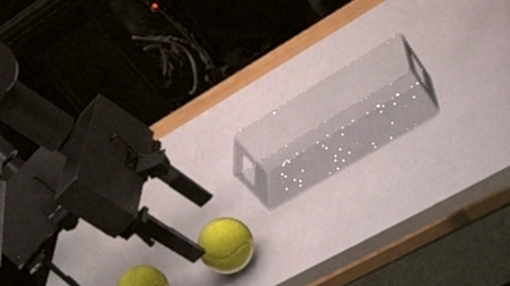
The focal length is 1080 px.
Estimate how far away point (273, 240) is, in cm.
131.5
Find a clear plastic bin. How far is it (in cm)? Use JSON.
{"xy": [291, 132], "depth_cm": 139.3}
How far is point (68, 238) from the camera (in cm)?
168.2
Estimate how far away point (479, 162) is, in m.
1.16
